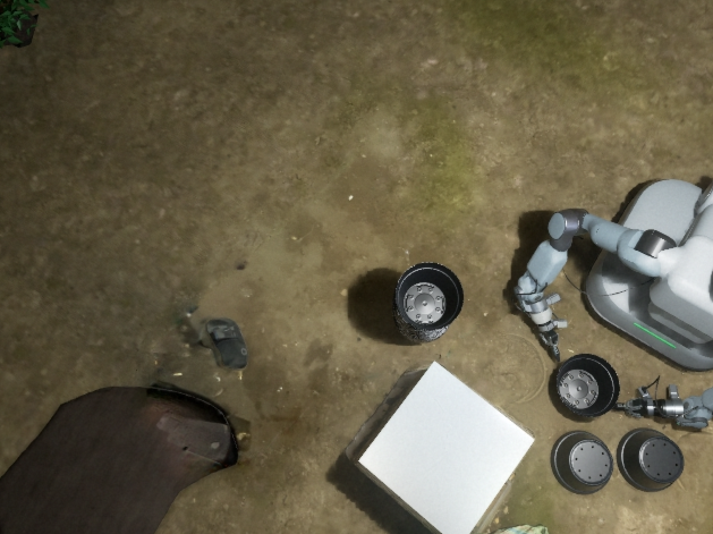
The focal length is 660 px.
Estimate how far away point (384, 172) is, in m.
2.851
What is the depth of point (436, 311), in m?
2.272
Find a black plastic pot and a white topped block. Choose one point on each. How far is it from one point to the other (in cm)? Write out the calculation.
Black plastic pot: at (660, 463), depth ~ 225.8 cm
White topped block: at (402, 445), depth ~ 212.2 cm
Gap across the image ~ 89.1 cm
Depth gap = 225.8 - 212.2 = 13.6 cm
Distance = sqrt(gap across the image**2 + depth gap**2) = sqrt(89.1**2 + 13.6**2) = 90.1 cm
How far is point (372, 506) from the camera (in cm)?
239.8
